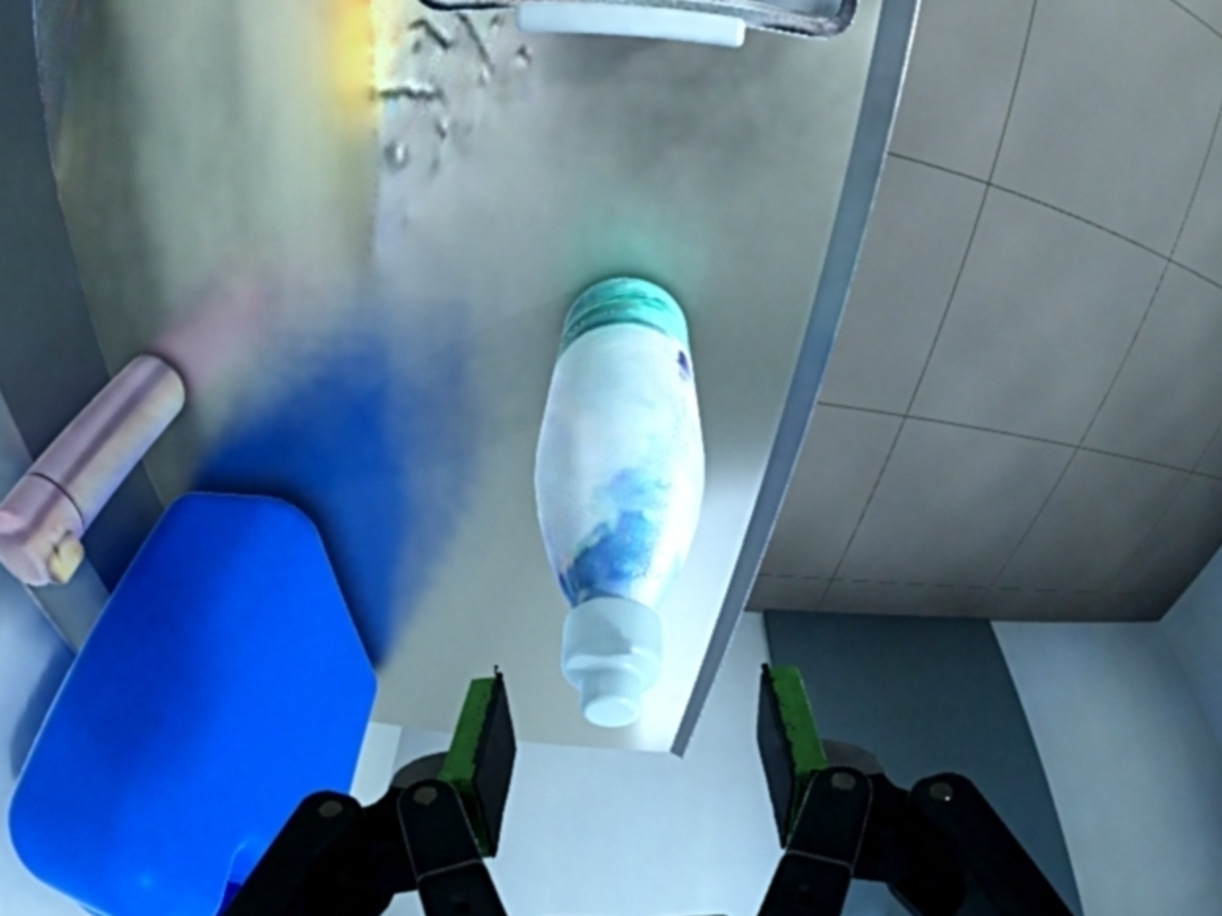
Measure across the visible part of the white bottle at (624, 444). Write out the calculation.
Physical size ≈ 7.0 cm
Edges: (539, 441), (703, 447)
Apparent size = √((703 − 539)² + (447 − 441)²) = 164 px
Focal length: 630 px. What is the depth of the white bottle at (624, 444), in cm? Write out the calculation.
Distance from the camera = focal length × physical size ÷ apparent size = 630 × 7.0 ÷ 164 = 26.9 cm
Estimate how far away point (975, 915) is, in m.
0.08
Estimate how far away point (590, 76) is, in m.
0.28
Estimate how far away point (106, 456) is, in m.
0.33
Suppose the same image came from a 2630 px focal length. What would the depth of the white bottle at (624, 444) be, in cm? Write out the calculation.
Distance from the camera = focal length × physical size ÷ apparent size = 2630 × 7.0 ÷ 164 = 112.3 cm
